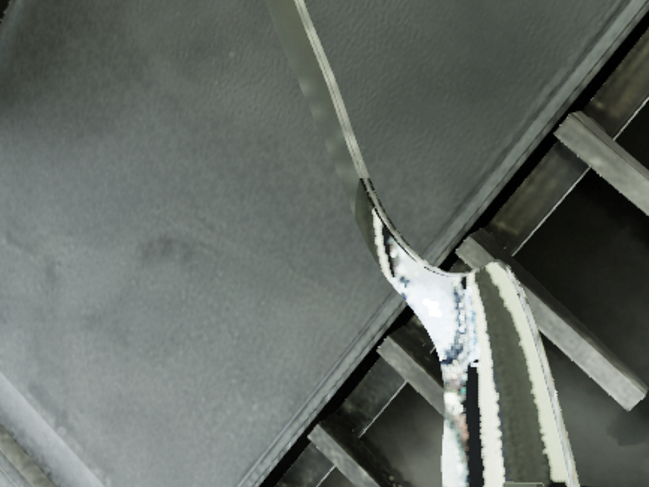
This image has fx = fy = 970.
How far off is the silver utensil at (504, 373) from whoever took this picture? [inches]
7.1 inches
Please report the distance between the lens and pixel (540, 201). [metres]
0.366 metres
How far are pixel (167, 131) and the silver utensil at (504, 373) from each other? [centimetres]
28.0 centimetres
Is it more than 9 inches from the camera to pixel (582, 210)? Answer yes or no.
Yes
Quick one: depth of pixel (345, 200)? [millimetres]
392 millimetres
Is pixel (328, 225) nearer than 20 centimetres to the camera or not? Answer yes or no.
No
